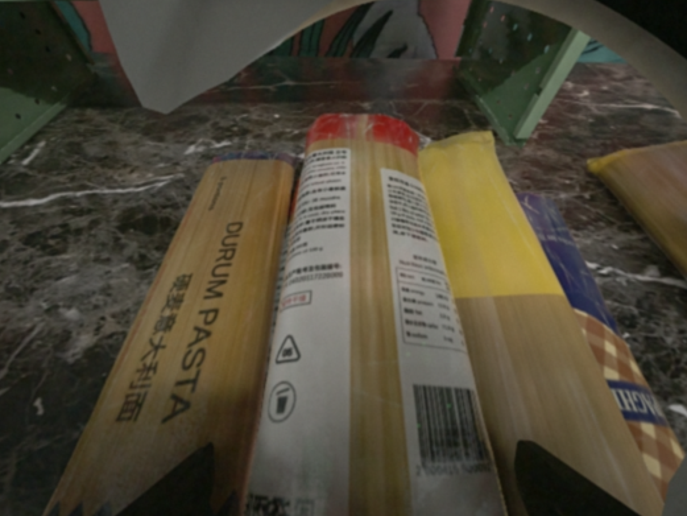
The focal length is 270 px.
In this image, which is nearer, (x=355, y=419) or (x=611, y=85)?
(x=355, y=419)

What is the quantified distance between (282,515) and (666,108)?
51.8cm

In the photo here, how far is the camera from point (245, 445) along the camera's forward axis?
10.4cm

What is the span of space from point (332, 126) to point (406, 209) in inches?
3.17

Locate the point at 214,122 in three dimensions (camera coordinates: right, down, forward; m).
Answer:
(-0.141, -0.152, 0.285)

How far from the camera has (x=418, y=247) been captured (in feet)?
0.38

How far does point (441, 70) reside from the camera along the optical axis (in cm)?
35.2

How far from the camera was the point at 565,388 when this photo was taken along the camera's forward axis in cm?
9.9

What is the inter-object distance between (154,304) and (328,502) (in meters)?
0.12

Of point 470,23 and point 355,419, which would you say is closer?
point 355,419

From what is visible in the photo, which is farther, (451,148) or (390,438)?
(451,148)

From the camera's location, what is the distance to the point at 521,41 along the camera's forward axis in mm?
235

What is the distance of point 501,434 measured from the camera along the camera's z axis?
100 mm

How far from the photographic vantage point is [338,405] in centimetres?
7.9

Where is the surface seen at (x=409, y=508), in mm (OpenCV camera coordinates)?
(16, 58, 68)

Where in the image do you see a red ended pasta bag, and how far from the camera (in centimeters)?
[425,481], 7.2 centimeters

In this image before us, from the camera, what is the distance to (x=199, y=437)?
0.10 m

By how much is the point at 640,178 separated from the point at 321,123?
9.72 inches
